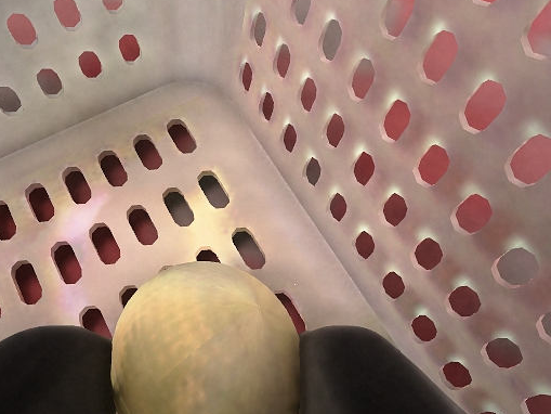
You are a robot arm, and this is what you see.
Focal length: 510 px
Q1. For this image, determine the depth of the perforated plastic basket @ (172, 79). Answer in mm.
A1. approximately 124 mm

Q2. what is distance between the perforated plastic basket @ (172, 79) and pixel (246, 389)
Answer in mm.
A2. approximately 81 mm

Q3. Let me know the depth of pixel (82, 282). Answer in mm.
A3. approximately 102 mm

Q4. Pixel (246, 389) or pixel (1, 81), farther from camera?
A4. pixel (1, 81)

Q5. how far pixel (240, 359) from pixel (1, 81)
Answer in mm.
A5. approximately 77 mm

Q6. Please report the distance between the lens and pixel (240, 359). Answer in mm.
A6. approximately 70 mm

Q7. Can you measure pixel (510, 156) to pixel (186, 390), in mm?
A7. approximately 52 mm

Q8. For the log: distance between pixel (117, 383) and pixel (82, 282), in mm?
A8. approximately 36 mm

